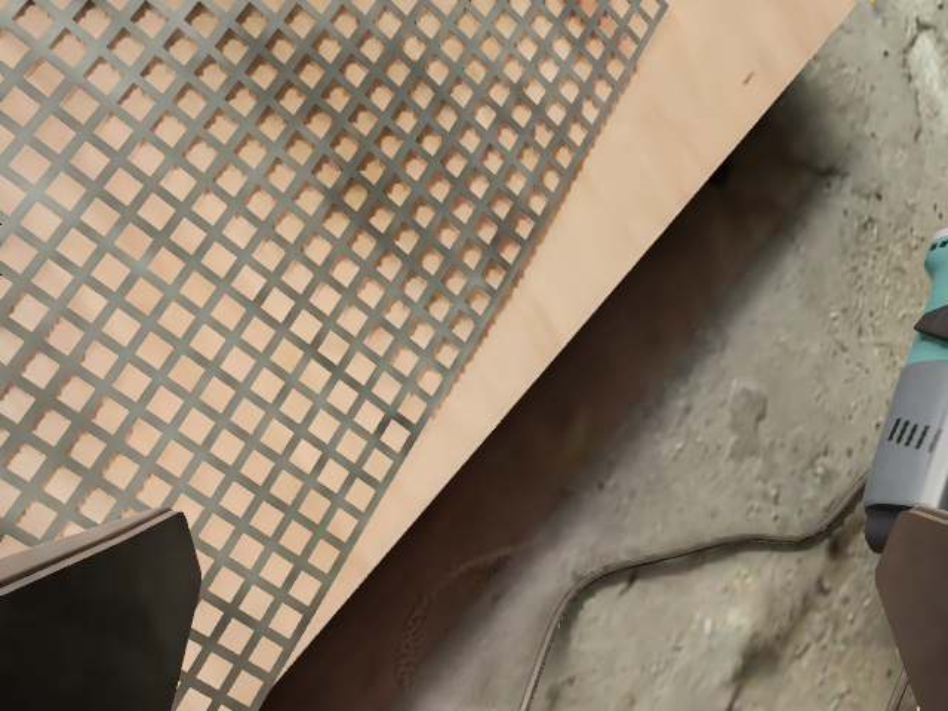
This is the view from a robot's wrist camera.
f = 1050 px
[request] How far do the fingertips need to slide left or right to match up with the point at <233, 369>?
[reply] It's 94 mm left.
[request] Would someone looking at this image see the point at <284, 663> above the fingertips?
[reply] No.
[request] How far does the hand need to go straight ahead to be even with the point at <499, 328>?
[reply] Approx. 270 mm.
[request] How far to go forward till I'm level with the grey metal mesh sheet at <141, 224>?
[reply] I'd say 234 mm.
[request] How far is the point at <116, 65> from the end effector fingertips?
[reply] It's 309 mm.
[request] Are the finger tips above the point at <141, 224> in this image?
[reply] No.
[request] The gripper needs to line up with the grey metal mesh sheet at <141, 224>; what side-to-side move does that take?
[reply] Approximately 123 mm left.
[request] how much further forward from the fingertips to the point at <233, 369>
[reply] Something like 212 mm.
